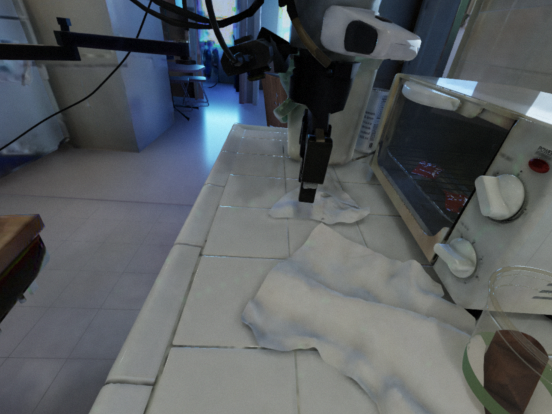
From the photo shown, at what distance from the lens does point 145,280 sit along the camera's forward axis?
54.77 inches

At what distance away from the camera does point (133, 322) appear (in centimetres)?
119.9

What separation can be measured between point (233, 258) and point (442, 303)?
0.770ft

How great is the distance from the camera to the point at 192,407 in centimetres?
19.7

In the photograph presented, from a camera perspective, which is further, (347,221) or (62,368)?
(62,368)

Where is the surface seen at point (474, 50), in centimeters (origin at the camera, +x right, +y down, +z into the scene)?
(50.8, -40.2, 62.9)

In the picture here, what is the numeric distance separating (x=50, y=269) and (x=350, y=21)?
5.908ft

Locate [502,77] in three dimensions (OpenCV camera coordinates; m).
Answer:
(0.504, -0.290, 0.547)

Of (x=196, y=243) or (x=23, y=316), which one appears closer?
(x=196, y=243)

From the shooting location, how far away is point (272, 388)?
0.689 ft

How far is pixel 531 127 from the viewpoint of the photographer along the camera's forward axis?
0.635 feet

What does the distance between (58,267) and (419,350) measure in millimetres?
1777

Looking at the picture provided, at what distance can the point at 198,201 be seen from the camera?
0.42 metres

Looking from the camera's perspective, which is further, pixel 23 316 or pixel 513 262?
pixel 23 316

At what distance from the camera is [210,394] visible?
0.20m

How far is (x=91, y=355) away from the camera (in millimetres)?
1078

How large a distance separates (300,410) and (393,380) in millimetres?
81
